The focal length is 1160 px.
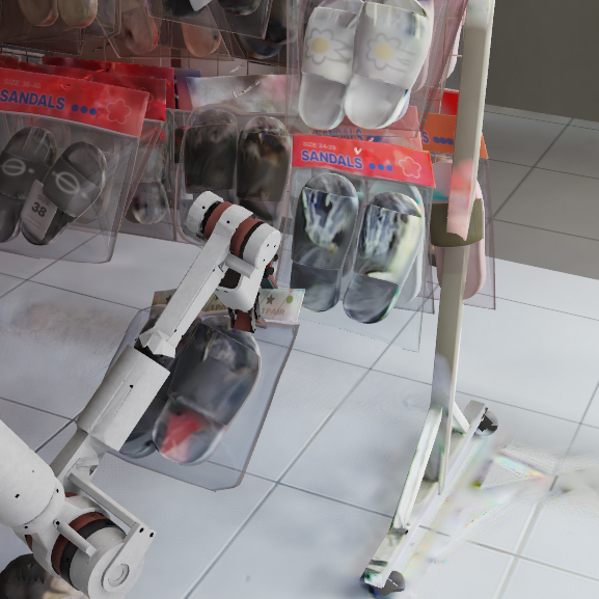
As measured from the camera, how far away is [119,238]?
8.970 feet

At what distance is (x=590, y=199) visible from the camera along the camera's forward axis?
3019 mm

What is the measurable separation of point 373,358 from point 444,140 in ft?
2.367

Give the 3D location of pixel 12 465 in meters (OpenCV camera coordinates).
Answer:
(-0.247, 0.143, 1.004)

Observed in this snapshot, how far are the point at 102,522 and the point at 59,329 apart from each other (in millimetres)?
1280

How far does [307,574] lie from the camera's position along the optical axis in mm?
1718

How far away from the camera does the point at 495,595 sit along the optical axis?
1.689 m

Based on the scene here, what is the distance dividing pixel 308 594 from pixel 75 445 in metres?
0.640

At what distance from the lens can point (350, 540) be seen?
1788mm

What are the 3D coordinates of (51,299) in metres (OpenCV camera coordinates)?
(-0.525, 0.000, 2.455)

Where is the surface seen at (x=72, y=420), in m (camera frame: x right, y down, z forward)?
(-0.401, 0.214, 2.055)

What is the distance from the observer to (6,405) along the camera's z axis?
209.3 centimetres

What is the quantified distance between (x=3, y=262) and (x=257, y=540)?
1115mm

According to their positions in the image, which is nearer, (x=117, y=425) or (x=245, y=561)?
(x=117, y=425)

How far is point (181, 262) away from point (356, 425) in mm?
741

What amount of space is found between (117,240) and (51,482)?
1.709 m

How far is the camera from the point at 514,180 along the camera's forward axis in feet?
10.264

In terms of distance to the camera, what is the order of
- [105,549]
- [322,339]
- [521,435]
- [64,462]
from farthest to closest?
[322,339] → [521,435] → [64,462] → [105,549]

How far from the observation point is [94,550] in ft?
3.520

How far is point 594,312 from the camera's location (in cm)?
246.4

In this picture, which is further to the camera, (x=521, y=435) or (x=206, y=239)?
(x=521, y=435)

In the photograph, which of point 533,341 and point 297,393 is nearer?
point 297,393

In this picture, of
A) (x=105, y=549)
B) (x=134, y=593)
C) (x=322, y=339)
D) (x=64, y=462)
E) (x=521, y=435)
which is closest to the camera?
(x=105, y=549)
